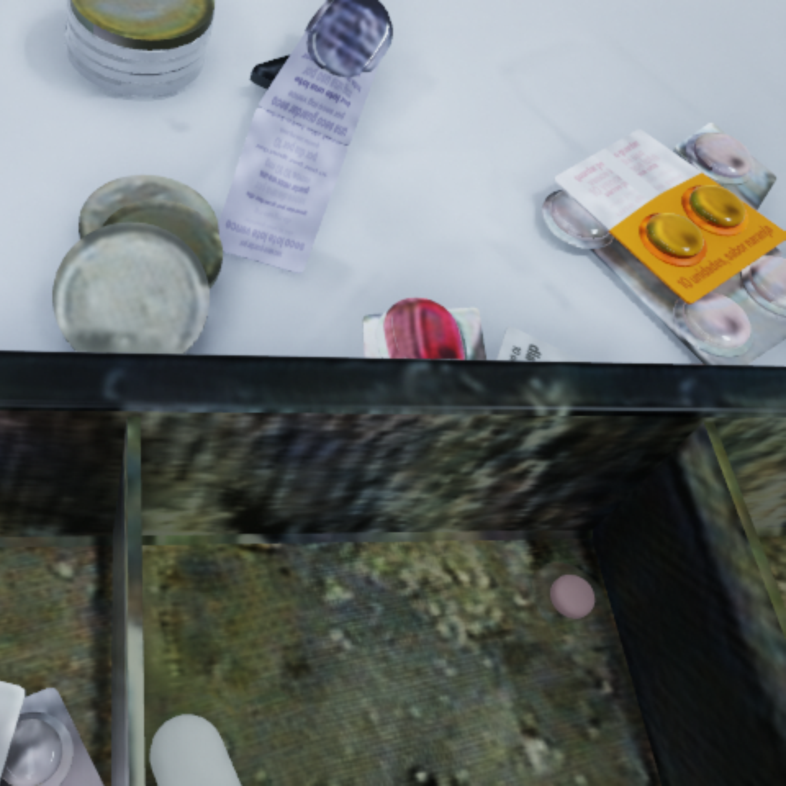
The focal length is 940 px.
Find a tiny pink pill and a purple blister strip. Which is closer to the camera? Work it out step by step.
Tiny pink pill: at (567, 603), depth ≈ 12.8 cm
Purple blister strip: at (277, 198), depth ≈ 16.4 cm
Depths: 12.8 < 16.4
Closer to the camera: tiny pink pill
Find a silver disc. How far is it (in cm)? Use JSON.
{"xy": [113, 72], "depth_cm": 17.1}
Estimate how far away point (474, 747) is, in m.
0.118
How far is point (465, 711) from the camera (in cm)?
12.1
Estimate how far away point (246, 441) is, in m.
0.108
